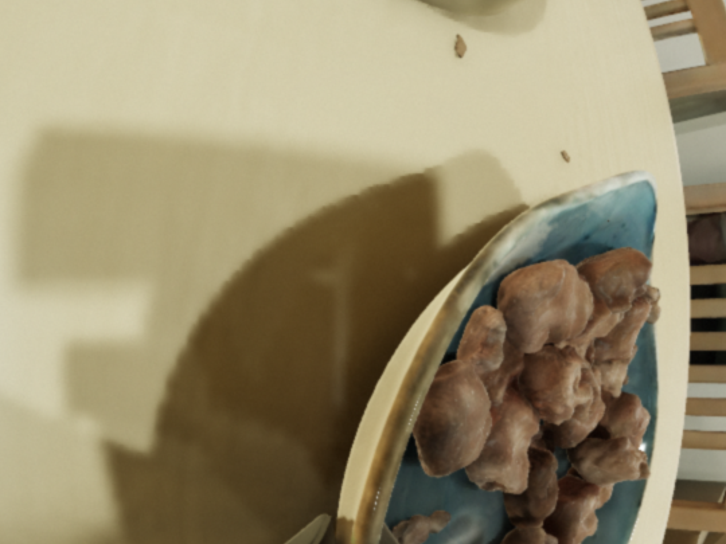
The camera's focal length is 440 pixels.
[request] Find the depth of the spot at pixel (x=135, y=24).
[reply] Somewhere near 8 centimeters.
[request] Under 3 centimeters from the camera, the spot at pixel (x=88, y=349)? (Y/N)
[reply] N
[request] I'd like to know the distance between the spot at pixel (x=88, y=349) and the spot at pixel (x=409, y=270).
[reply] Straight line: 9 centimeters.
